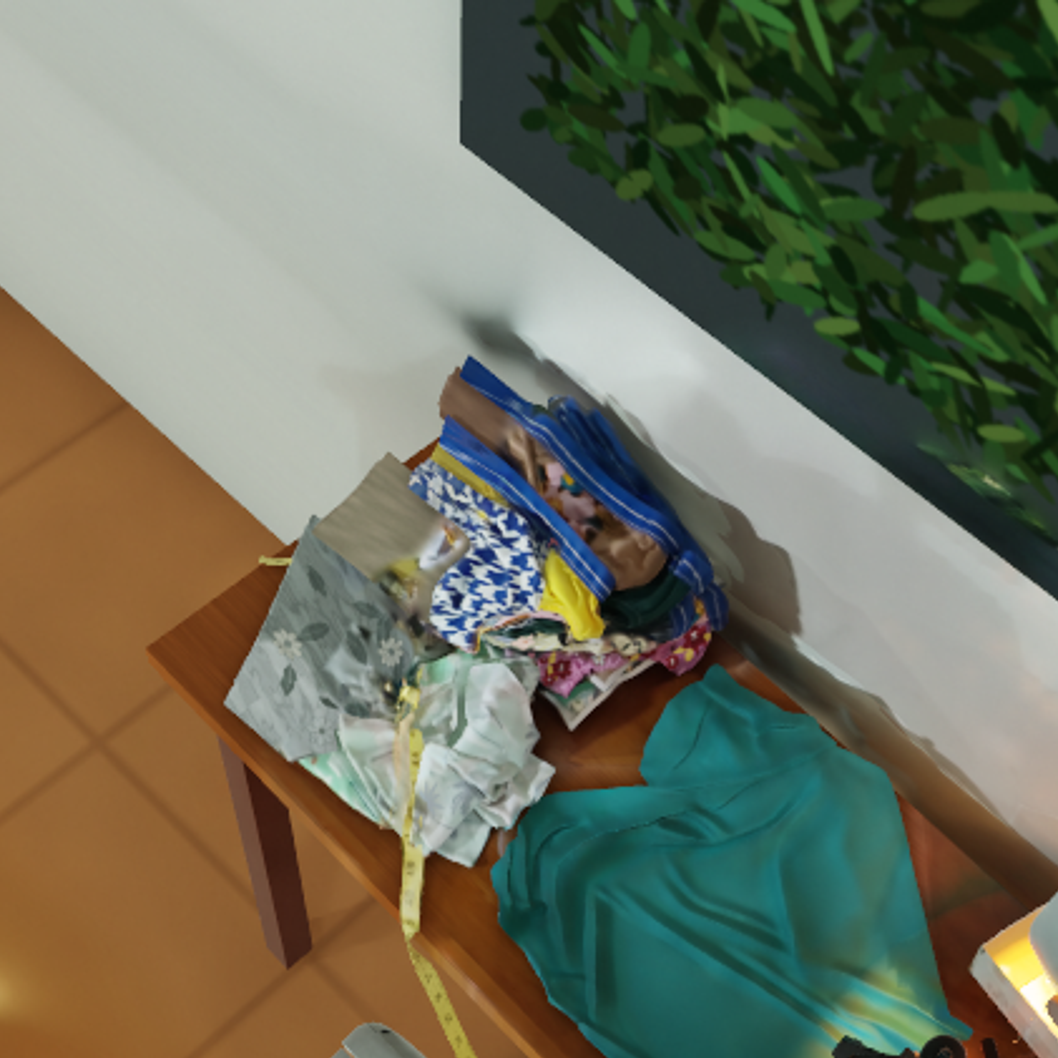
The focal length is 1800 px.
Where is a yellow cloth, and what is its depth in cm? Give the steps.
Pixel: (579, 601)
Opposite edges: (545, 571), (596, 638)
Apparent span = √((596 − 545)² + (638 − 571)²) = 84 px
Real span ≈ 7.8 cm
Distance = focal length × real span ÷ apparent span = 1800 × 7.8 ÷ 84 = 167.1 cm
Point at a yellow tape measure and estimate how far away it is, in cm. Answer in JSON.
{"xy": [428, 976], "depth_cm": 168.6}
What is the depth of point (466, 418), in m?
1.77
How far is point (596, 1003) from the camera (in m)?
1.60
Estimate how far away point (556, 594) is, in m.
1.68
